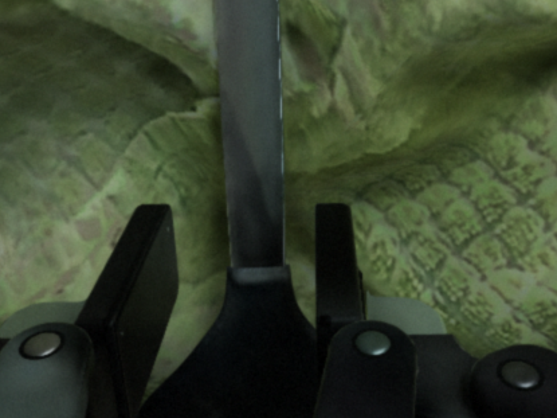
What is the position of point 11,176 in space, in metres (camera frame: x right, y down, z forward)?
(-0.065, -0.008, 0.168)

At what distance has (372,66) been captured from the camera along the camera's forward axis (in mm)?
137

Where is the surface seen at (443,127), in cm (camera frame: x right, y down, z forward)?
(3.7, -1.8, 14.7)

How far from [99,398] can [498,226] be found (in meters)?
0.103

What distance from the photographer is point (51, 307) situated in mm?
108

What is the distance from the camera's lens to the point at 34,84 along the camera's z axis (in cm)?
15.3

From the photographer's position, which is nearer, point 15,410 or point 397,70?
point 15,410

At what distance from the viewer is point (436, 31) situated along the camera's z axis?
128 millimetres

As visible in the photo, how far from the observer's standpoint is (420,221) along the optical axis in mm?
168

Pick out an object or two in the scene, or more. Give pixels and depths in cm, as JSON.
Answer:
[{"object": "spatula", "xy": [247, 359], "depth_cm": 15.7}]

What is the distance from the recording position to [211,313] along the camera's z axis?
7.07 inches

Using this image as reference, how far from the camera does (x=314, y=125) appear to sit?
5.86 inches

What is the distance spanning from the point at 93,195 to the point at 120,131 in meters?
0.017

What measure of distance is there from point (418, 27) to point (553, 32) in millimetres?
27

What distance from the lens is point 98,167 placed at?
0.168 metres

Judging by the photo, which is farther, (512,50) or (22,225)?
(22,225)

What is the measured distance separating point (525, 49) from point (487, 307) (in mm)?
66

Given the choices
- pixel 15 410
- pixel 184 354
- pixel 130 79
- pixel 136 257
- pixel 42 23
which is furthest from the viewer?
pixel 184 354
